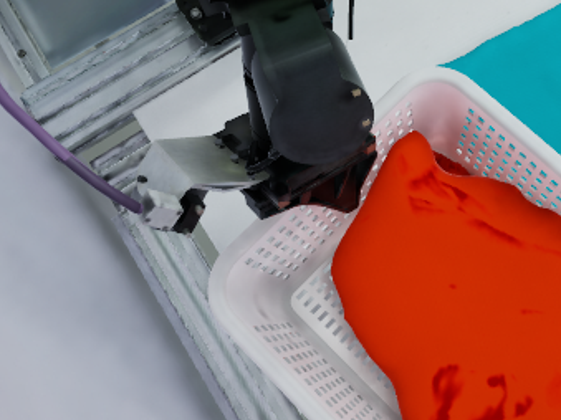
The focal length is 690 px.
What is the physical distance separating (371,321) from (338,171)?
13.9 centimetres

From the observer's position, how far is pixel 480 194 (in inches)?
21.64

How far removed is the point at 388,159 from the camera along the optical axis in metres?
0.567

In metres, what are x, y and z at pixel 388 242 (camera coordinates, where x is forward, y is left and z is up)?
(0.560, -0.088, -0.026)

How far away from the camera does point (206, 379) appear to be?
0.700 m

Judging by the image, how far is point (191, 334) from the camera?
72.3 cm

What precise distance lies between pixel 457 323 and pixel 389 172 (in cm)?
13.3

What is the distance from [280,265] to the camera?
574mm

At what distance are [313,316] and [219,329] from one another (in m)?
0.139

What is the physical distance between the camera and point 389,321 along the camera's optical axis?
0.551 m

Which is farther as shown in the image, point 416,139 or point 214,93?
point 214,93

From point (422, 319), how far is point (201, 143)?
219 millimetres

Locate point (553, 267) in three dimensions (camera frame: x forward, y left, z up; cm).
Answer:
(51.5, -21.1, -4.5)

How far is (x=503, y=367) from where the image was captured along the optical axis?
51.2 centimetres

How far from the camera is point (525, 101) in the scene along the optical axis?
2.252 ft

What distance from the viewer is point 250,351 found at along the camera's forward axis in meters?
0.504

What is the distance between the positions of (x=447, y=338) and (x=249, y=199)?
0.635 ft

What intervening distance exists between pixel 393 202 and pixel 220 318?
16.3 cm

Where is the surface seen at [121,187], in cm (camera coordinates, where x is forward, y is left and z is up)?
(78.3, 16.6, 2.5)
